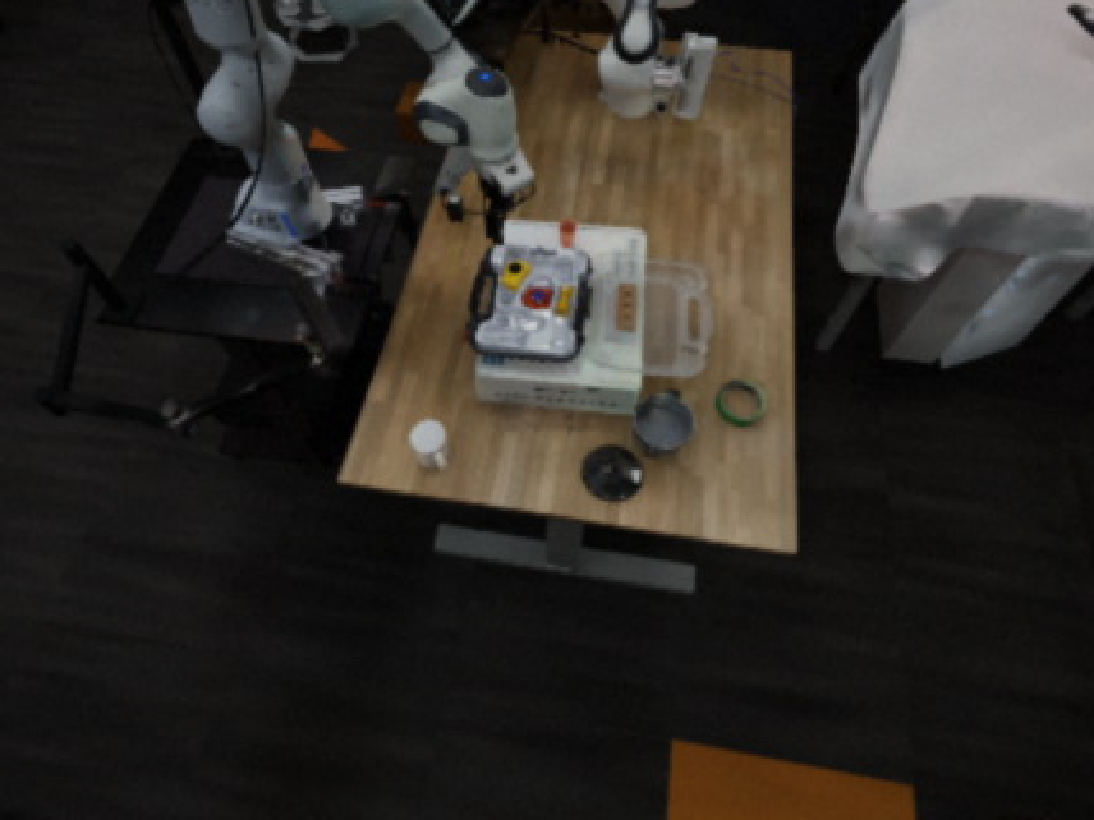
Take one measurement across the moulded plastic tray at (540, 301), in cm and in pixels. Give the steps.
Actual size ≈ 17.4 cm
Edges: (496, 295), (577, 306)
Apparent size = √((577 - 496)² + (306 - 295)²) = 82 px
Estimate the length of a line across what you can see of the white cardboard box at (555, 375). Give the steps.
Actual size ≈ 33.3 cm
Edges: (476, 369), (641, 383)
Apparent size = √((641 - 476)² + (383 - 369)²) = 166 px
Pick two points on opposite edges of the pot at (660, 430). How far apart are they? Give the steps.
Actual size ≈ 13.6 cm
Edges: (639, 448), (684, 402)
Apparent size = √((684 - 639)² + (448 - 402)²) = 64 px
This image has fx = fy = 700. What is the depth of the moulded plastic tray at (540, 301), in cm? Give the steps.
Depth = focal length × actual size / apparent size = 700 × 17.4 / 82 = 148.5 cm
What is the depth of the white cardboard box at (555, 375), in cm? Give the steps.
Depth = focal length × actual size / apparent size = 700 × 33.3 / 166 = 140.4 cm
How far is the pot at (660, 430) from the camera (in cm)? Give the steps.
Depth = focal length × actual size / apparent size = 700 × 13.6 / 64 = 148.8 cm
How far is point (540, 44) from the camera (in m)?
2.130
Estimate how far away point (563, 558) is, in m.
1.937
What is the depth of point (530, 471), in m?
1.423
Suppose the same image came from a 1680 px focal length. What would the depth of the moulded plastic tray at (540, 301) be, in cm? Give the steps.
Depth = focal length × actual size / apparent size = 1680 × 17.4 / 82 = 356.5 cm
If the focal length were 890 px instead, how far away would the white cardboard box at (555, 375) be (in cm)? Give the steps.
Depth = focal length × actual size / apparent size = 890 × 33.3 / 166 = 178.5 cm
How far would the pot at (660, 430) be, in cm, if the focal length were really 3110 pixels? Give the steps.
Depth = focal length × actual size / apparent size = 3110 × 13.6 / 64 = 660.9 cm
